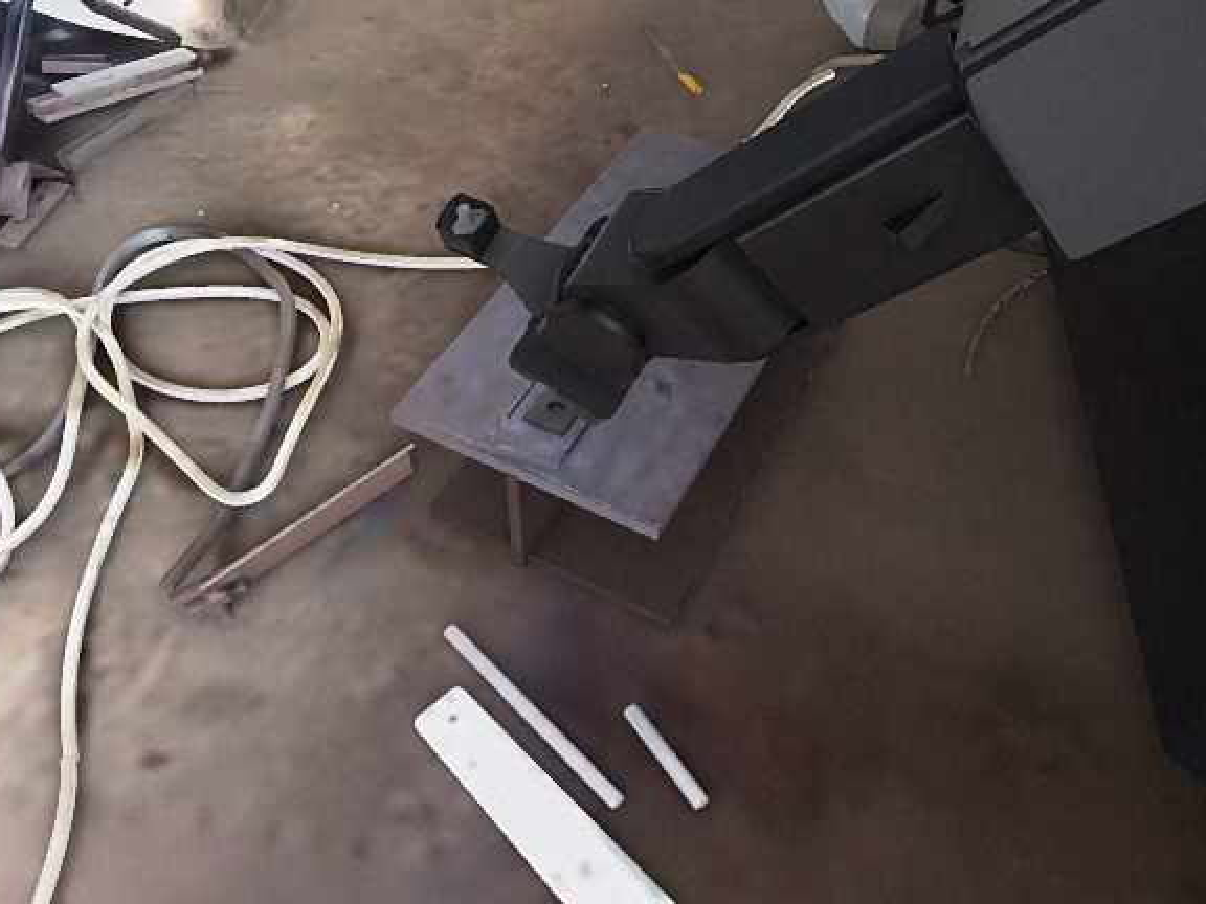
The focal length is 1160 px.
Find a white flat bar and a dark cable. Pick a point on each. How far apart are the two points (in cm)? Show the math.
White flat bar: at (585, 850), depth ≈ 66.6 cm
Dark cable: at (258, 262), depth ≈ 103.6 cm
Gap across the image ≈ 47.3 cm
Depth gap = 103.6 − 66.6 = 37.0 cm
Straight-line distance = √(gap across the image² + depth gap²) = √(47.3² + 37.0²) = 60.1 cm
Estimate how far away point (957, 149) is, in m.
0.420
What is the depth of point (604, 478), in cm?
72.7
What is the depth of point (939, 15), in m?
1.200
